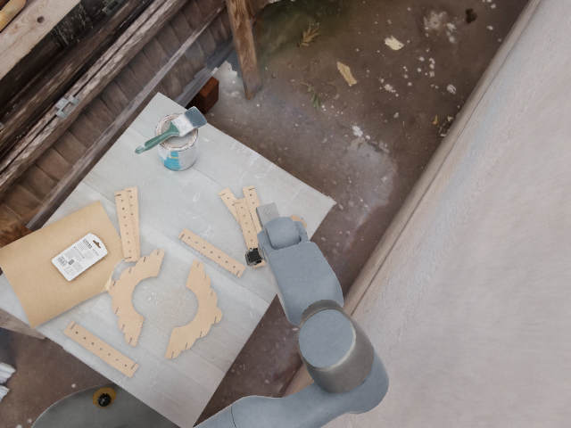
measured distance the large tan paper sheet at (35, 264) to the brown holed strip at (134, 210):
0.27 m.
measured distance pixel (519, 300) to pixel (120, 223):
0.98 m.
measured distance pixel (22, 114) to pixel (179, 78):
0.65 m.
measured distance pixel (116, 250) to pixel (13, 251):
0.24 m.
